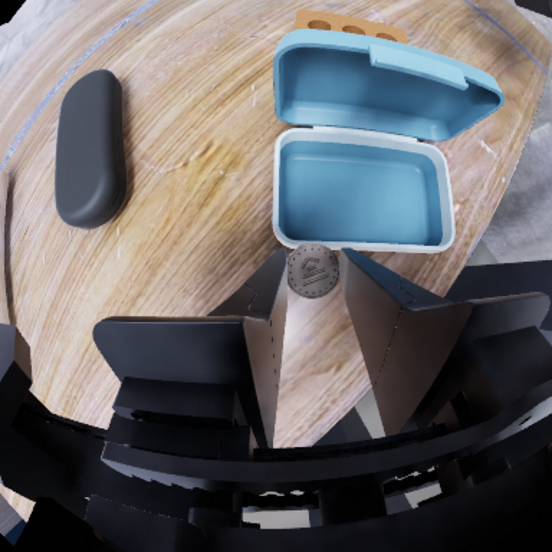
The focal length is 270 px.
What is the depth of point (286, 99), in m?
0.14
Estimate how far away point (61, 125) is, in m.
0.14
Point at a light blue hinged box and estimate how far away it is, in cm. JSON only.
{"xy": [368, 167], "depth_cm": 17.9}
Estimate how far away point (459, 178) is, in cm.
18.4
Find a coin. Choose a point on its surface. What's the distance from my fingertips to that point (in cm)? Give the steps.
Where the fingertips would meet: at (308, 260), depth ~ 11.1 cm
Coin: at (318, 281), depth ~ 11.4 cm
Forward = object depth - fingertip depth = 11.4 - 11.1 = 0.3 cm
Right of the fingertips ~ 0.5 cm
Down from the fingertips ~ 0.9 cm
Total distance = sqrt(forward**2 + right**2 + down**2) = sqrt(0.3**2 + 0.5**2 + 0.9**2) = 1.1 cm
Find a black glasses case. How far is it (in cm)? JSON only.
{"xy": [81, 114], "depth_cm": 14.4}
